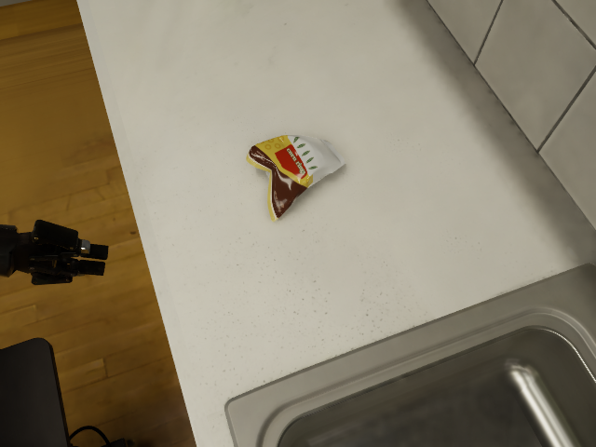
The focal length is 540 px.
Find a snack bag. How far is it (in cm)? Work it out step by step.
Pixel: (299, 162)
Edges: (267, 139), (307, 188)
Size in the image = √((307 - 267)² + (188 - 139)²) = 63 px
True size ≈ 9.6 cm
Depth = focal length × true size / size in the image = 540 × 9.6 / 63 = 82.3 cm
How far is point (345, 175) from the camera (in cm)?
83.1
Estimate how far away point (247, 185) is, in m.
0.81
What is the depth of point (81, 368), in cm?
151.5
